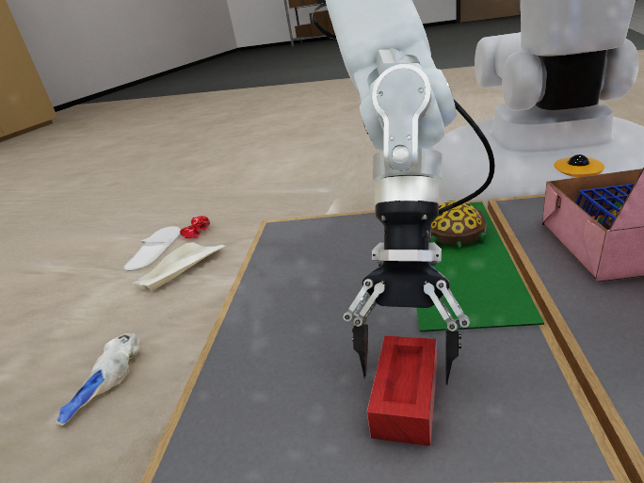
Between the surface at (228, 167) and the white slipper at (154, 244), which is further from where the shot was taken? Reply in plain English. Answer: My answer is the surface at (228, 167).
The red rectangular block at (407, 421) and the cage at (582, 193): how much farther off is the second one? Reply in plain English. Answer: By about 28.9 centimetres.
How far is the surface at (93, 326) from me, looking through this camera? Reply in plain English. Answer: I'd estimate 115.7 centimetres.
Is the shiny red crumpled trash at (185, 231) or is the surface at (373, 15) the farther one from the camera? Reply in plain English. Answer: The shiny red crumpled trash at (185, 231), I'd say.
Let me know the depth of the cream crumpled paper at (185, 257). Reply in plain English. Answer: I'd say 138.1 centimetres.
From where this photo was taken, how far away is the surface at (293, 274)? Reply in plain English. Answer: Maybe 77.2 centimetres.
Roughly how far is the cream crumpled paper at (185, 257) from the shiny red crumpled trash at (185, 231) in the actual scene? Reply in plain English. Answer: Roughly 15.1 centimetres.
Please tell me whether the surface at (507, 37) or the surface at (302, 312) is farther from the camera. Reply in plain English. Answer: The surface at (507, 37) sits farther back.
